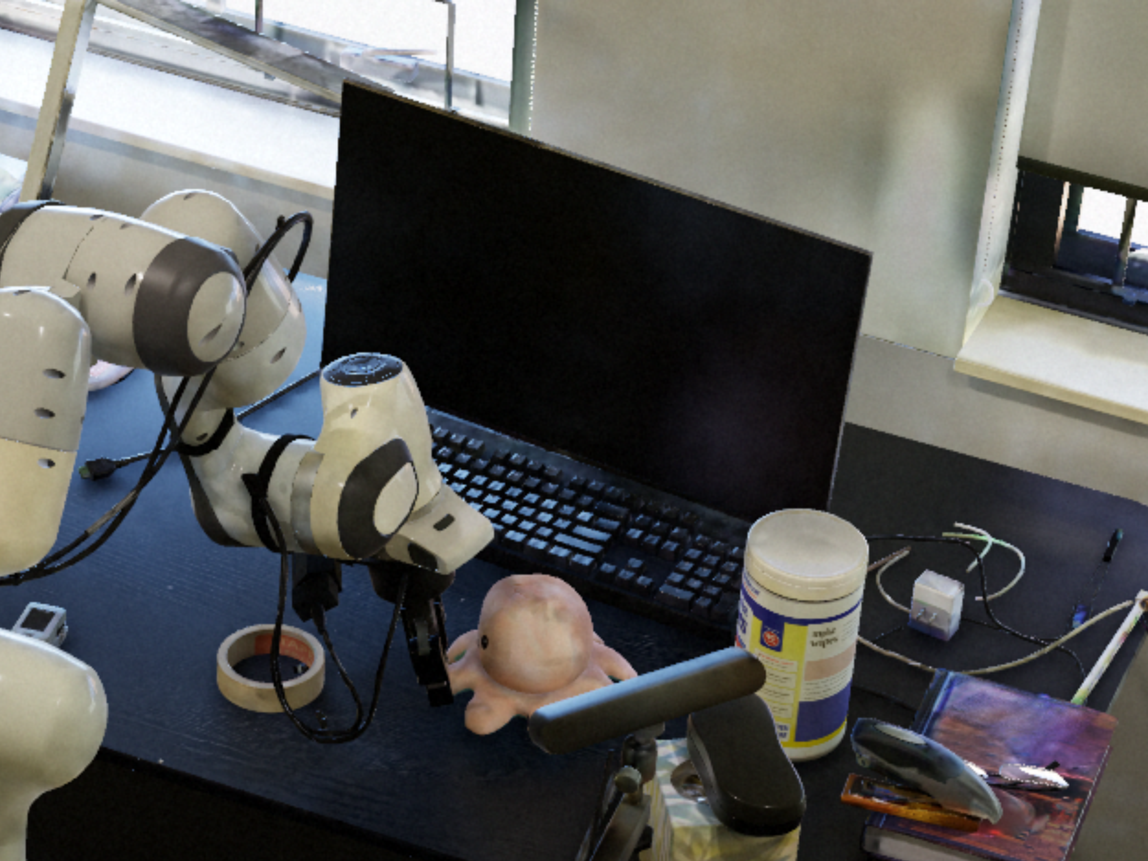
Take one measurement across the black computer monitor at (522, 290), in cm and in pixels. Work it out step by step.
Real span ≈ 53.7 cm
Edges: (330, 227), (848, 399)
Apparent span = √((848 - 330)² + (399 - 227)²) = 546 px
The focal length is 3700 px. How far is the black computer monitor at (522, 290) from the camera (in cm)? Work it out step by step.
Distance from the camera = focal length × real span / apparent span = 3700 × 53.7 / 546 = 363.9 cm
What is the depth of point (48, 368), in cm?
267.4
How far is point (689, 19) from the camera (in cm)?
371.4
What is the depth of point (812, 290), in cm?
332.3
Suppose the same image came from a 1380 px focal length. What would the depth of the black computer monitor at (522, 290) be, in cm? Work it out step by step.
Distance from the camera = focal length × real span / apparent span = 1380 × 53.7 / 546 = 135.7 cm
